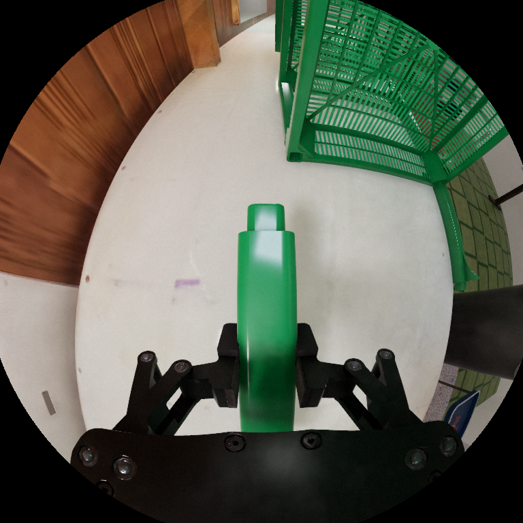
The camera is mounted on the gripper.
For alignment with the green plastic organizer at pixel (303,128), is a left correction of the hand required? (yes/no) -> no
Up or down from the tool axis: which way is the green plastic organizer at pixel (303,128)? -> up
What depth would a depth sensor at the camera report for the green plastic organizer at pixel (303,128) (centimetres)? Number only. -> 19.1
